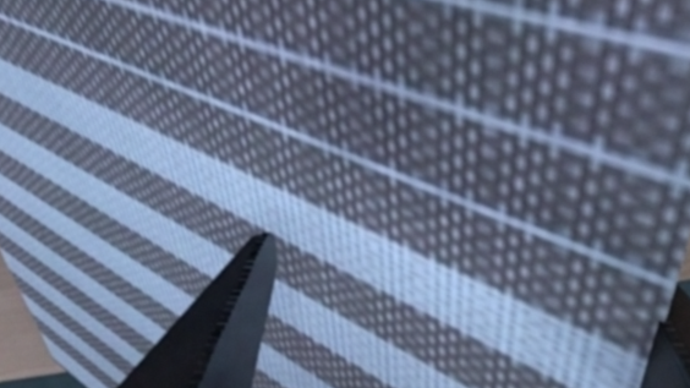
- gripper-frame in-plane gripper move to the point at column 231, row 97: left 3.1 cm and up 1.4 cm
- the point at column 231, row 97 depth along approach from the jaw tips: 1.6 cm
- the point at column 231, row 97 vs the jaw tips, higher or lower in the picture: higher
